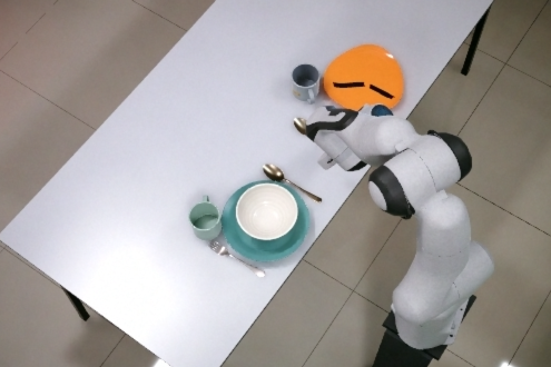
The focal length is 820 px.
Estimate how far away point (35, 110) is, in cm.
338.7
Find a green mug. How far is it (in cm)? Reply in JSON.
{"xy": [204, 212], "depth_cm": 232.8}
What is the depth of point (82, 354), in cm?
295.2
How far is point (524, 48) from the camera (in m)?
3.443
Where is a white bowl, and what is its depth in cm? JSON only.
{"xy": [271, 202], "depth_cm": 232.3}
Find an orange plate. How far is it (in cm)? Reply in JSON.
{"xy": [369, 78], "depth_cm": 251.1}
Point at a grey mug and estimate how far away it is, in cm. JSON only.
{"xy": [303, 81], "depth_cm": 251.7}
